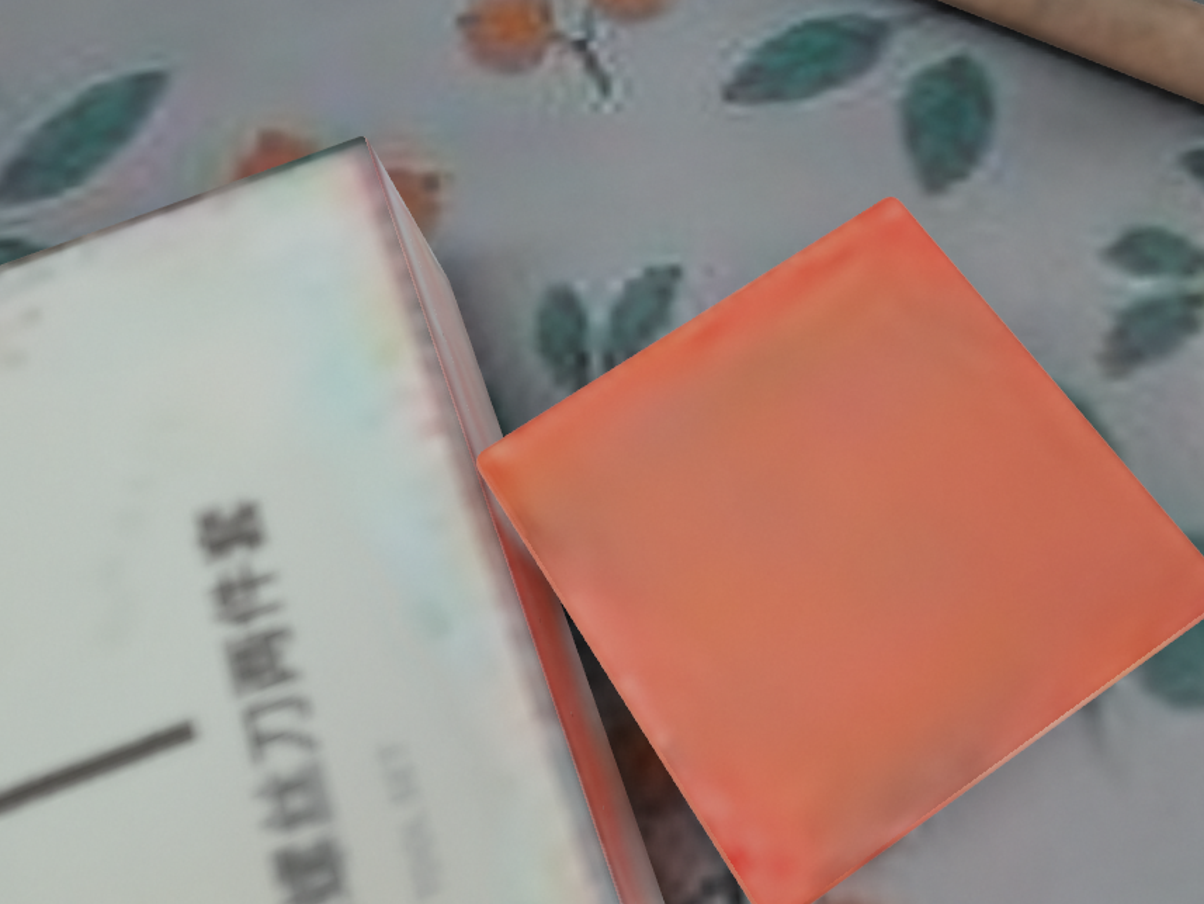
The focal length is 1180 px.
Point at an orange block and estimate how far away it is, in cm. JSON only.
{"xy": [904, 499], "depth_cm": 14.7}
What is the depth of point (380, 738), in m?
0.158
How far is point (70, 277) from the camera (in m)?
0.185
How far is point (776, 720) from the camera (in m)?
0.139
